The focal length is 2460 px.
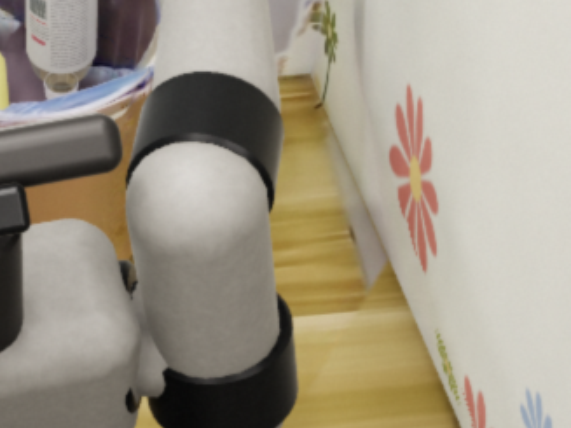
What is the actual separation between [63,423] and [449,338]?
59.8 cm

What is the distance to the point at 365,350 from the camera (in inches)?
87.17

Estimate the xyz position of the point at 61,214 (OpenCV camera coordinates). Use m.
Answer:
(-0.193, 0.000, 2.119)

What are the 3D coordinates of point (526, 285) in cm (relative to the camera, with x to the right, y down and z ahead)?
(17.2, 5.1, 177.4)

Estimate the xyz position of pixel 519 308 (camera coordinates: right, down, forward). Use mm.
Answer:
(170, 69, 1798)

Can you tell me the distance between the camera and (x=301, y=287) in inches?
88.72

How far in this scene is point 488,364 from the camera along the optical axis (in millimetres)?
1912

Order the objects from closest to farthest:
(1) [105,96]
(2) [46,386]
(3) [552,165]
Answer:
(2) [46,386], (3) [552,165], (1) [105,96]

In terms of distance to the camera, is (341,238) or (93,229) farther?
(341,238)

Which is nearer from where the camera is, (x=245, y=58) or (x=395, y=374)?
(x=245, y=58)

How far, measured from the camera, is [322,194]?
2325mm

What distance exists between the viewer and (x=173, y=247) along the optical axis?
140.5 centimetres

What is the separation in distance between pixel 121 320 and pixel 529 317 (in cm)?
41.2

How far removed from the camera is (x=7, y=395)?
145.4 centimetres

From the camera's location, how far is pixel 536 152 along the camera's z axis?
1.707 meters

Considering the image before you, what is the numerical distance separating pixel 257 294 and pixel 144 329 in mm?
84

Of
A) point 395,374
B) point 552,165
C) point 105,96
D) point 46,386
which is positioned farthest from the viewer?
point 395,374

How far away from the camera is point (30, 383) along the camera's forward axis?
1.453 meters

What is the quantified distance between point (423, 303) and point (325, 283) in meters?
0.119

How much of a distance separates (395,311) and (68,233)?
78.3cm

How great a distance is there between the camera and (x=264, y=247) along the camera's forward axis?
1439 mm

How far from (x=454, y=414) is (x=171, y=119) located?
31.86 inches

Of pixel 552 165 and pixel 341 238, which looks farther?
pixel 341 238
